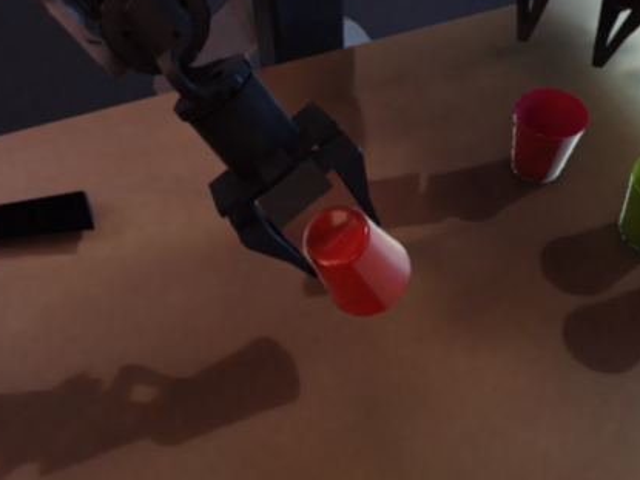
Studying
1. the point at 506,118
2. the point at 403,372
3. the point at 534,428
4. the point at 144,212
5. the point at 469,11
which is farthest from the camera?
the point at 469,11

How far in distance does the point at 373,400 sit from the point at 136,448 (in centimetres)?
21.1

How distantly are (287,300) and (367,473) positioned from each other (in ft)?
0.622

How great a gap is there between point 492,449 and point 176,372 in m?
0.294

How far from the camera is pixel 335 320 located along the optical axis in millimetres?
673

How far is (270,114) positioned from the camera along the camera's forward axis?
473 mm

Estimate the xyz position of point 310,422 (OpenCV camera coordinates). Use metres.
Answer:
(-0.008, 0.161, 0.611)

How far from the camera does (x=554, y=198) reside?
2.480 feet

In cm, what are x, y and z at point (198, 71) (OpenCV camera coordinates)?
(-8.7, -12.0, 50.0)

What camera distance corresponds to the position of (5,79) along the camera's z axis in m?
2.072

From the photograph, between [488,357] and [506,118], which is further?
[506,118]

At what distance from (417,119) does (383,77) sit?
87 mm

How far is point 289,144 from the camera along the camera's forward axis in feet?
1.582

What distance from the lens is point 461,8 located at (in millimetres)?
2209

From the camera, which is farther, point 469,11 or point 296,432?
point 469,11

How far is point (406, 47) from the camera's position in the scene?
0.925m

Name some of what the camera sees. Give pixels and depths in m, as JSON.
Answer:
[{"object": "red cup", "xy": [355, 269], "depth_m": 0.524}, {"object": "crimson cup", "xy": [554, 121], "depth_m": 0.765}]

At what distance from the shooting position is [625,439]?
1.929 feet
